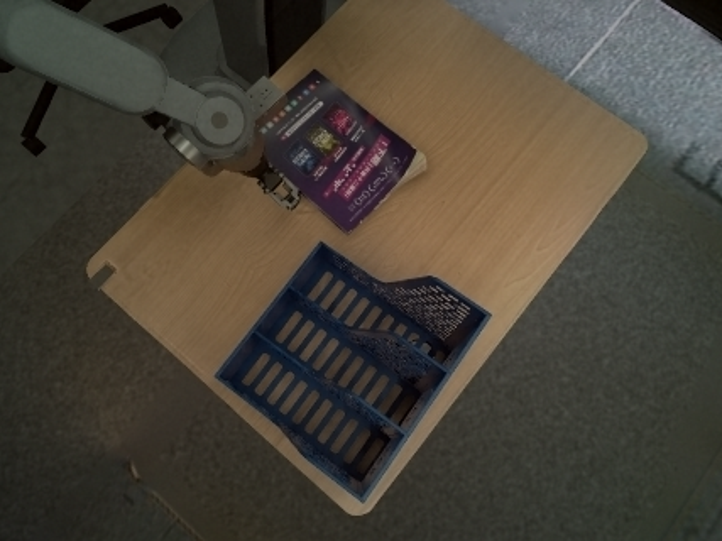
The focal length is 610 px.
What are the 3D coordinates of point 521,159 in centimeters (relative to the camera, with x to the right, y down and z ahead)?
(27.5, -19.0, 105.0)

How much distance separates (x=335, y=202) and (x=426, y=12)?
41.5cm

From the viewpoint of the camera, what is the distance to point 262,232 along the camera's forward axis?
1.011 m

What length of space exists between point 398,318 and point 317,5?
0.672 meters

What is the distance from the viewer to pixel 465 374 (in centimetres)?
94.9

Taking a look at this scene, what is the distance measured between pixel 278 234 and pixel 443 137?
1.090 ft

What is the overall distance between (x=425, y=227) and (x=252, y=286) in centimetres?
29.9

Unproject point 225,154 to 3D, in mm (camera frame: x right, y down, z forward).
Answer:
(-158, -135, 712)

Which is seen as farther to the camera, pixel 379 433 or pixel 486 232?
pixel 486 232

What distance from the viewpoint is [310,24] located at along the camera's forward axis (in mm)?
1257

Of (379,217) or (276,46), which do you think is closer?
(379,217)

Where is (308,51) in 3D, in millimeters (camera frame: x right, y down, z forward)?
(-95, -397, 1107)

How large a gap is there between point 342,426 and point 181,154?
466 millimetres

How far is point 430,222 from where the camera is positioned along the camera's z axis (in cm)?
101.8

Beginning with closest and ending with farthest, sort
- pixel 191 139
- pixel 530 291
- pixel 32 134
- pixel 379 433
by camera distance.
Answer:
pixel 191 139
pixel 379 433
pixel 530 291
pixel 32 134

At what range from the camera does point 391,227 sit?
3.329 feet

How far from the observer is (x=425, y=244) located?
1007mm

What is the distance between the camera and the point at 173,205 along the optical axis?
1.023 metres

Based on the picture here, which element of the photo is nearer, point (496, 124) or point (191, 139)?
point (191, 139)

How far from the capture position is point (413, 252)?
3.290ft

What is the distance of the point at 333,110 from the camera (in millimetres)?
1062

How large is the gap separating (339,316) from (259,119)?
1.129 feet

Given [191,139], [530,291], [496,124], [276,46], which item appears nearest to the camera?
[191,139]
